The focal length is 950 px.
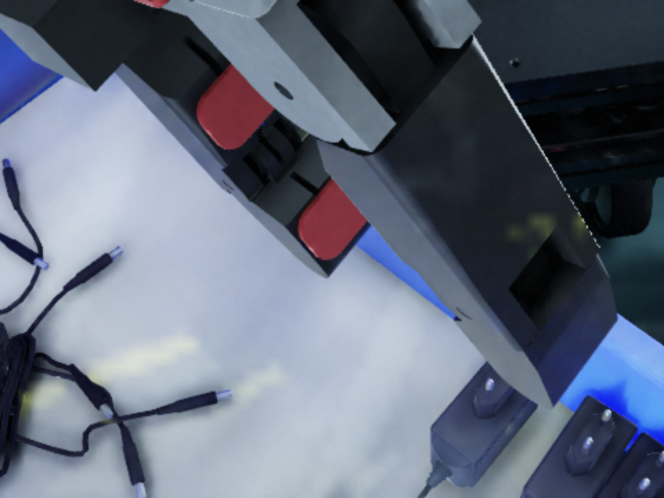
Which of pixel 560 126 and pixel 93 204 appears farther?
pixel 560 126

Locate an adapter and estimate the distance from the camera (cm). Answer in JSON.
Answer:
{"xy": [473, 451], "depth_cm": 51.5}

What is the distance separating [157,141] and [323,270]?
33.8 centimetres

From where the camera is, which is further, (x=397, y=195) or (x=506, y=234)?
(x=506, y=234)

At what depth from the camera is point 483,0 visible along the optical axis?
83.6cm

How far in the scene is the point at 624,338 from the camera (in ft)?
1.58

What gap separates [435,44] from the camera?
0.23 m

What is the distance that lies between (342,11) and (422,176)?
44 mm

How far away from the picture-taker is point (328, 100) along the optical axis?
20.4cm

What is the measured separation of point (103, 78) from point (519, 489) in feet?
1.32

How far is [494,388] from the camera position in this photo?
0.51 meters

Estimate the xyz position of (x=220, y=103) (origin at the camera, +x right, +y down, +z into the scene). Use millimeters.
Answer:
(-39, -51, 331)

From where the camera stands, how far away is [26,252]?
2.150 feet

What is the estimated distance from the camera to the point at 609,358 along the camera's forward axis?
0.49 m

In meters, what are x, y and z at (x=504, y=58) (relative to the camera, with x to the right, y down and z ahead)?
(0.146, -0.162, 0.802)

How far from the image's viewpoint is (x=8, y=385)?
0.59 metres

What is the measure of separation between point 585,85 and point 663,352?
382 mm

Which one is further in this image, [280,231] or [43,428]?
[43,428]
